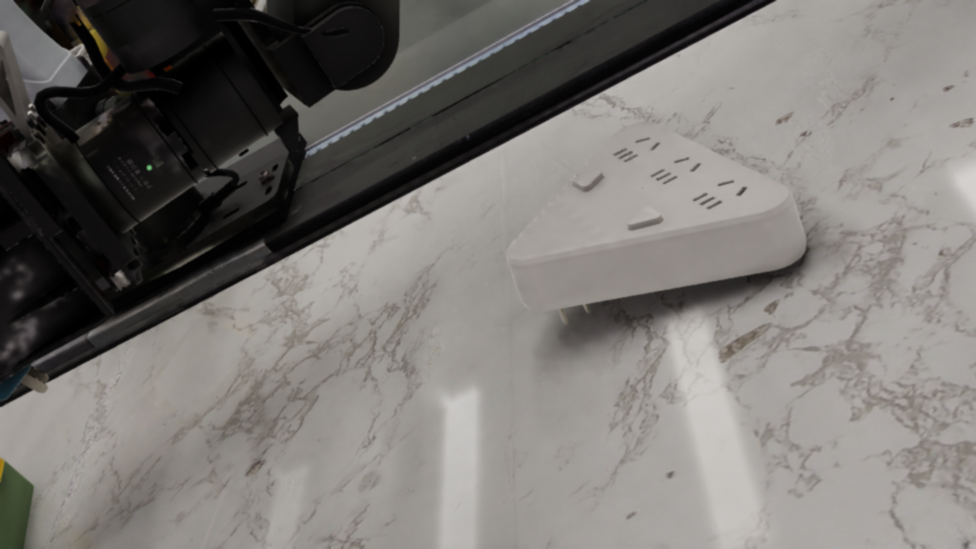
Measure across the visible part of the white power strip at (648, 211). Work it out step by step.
True size ≈ 12.7 cm
Endpoints: (507, 248), (772, 179)
Size in the image = √((772 − 507)² + (248 − 179)²) = 274 px
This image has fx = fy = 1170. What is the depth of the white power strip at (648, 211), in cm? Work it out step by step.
Depth = focal length × true size ÷ size in the image = 1170 × 12.7 ÷ 274 = 54.2 cm
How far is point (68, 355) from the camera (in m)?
0.94
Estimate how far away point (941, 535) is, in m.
0.38
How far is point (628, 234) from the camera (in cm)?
53.2
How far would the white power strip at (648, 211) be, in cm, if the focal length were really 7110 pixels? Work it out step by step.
Depth = focal length × true size ÷ size in the image = 7110 × 12.7 ÷ 274 = 329.6 cm
